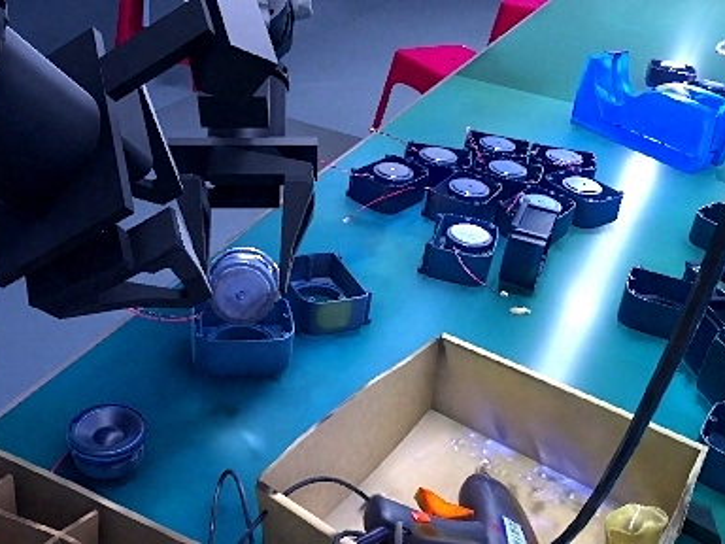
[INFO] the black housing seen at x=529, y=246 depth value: 79.5cm
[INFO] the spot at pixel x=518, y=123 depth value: 123.9cm
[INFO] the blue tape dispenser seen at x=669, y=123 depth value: 115.0cm
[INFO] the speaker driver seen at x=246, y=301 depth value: 56.1cm
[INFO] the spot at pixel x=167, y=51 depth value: 31.6cm
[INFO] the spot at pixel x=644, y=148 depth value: 118.3cm
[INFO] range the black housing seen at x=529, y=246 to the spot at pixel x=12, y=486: 49.4cm
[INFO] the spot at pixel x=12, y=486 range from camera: 49.1cm
